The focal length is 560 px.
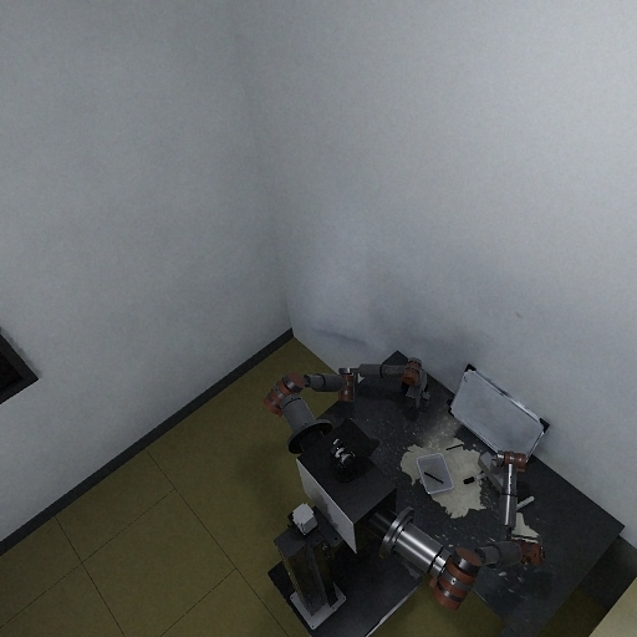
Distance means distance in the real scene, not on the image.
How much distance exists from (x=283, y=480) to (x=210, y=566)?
586mm

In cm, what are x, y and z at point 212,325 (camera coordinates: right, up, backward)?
(-61.4, -3.9, -325.0)

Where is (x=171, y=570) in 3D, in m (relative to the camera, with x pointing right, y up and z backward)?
(-0.777, -1.327, -2.968)

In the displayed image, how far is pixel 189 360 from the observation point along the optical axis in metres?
3.286

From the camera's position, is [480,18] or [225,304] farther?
[225,304]

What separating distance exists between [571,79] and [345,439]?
1118 mm

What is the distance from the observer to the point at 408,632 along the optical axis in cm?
268.8

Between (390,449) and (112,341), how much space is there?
1454mm

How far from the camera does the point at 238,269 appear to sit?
10.299 ft

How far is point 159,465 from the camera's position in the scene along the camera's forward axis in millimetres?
3359

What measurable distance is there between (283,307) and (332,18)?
2032 millimetres

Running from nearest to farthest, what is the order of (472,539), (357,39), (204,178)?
(357,39) < (472,539) < (204,178)

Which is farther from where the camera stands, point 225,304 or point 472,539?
point 225,304

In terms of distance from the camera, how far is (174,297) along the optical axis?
115.33 inches

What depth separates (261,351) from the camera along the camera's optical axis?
3.721 metres

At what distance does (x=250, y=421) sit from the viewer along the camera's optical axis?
11.478ft

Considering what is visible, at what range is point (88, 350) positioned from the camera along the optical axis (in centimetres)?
273.2
